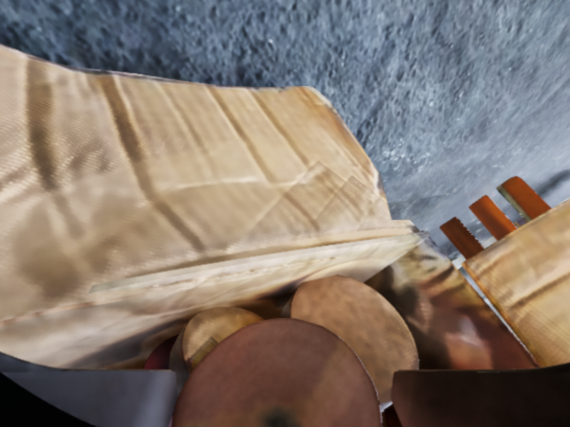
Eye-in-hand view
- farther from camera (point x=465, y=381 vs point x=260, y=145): point x=260, y=145
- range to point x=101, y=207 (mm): 119
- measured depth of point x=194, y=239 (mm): 133
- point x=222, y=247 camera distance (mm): 138
